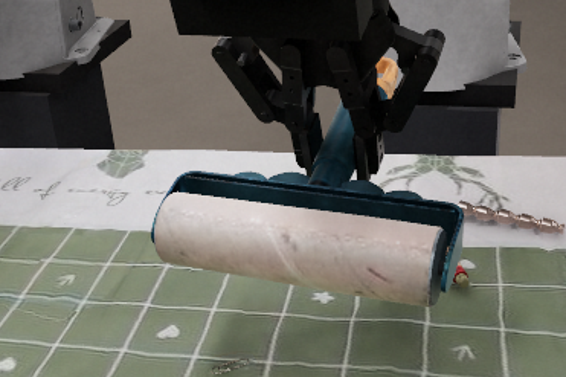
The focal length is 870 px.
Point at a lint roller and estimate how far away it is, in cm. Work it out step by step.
Pixel: (247, 212)
Endpoints: (193, 170), (463, 218)
Apparent size = sqrt((463 - 193)^2 + (218 - 170)^2) = 274 px
Real size: about 16.4 cm
Distance = focal length * real size / apparent size = 870 * 16.4 / 274 = 52.1 cm
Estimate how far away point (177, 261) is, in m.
0.503
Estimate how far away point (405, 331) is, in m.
0.554
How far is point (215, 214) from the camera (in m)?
0.487
